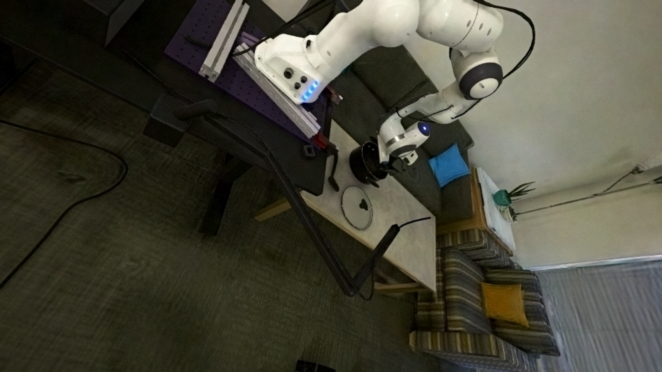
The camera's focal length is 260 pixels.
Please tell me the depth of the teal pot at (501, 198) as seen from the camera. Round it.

about 2.3 m

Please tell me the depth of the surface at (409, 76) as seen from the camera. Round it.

about 1.8 m

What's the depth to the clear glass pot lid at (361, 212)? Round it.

about 1.3 m

